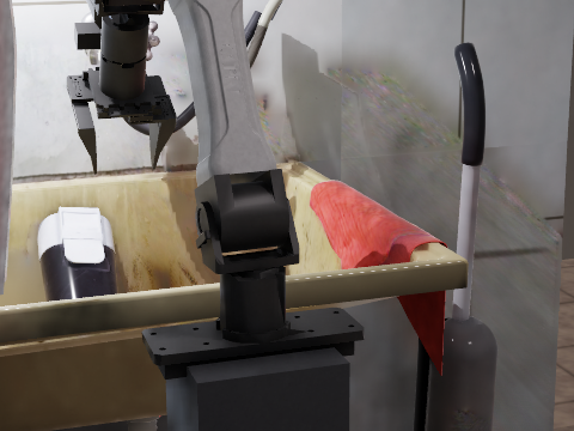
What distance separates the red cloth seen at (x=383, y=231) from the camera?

1.40 meters.

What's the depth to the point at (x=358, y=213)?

1.48 meters.

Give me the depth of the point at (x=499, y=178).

1.93 meters.

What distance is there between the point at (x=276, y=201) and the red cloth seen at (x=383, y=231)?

0.44 meters.

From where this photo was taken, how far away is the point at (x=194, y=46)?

1.01 meters.

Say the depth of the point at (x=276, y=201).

0.98 meters.

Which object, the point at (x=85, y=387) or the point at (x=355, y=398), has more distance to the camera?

The point at (x=355, y=398).

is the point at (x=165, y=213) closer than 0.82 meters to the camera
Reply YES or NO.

NO.

